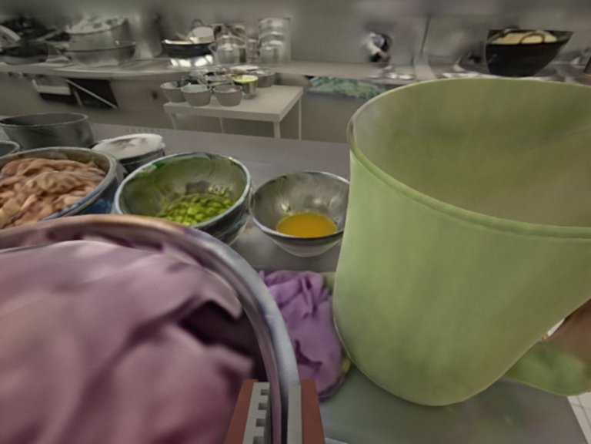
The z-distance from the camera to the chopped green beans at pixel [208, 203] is 373 millimetres.
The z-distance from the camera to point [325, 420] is 223 millimetres.
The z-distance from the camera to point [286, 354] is 82 millimetres.
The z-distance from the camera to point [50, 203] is 324 millimetres.
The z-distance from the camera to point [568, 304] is 143 millimetres.
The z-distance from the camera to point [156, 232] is 123 millimetres.
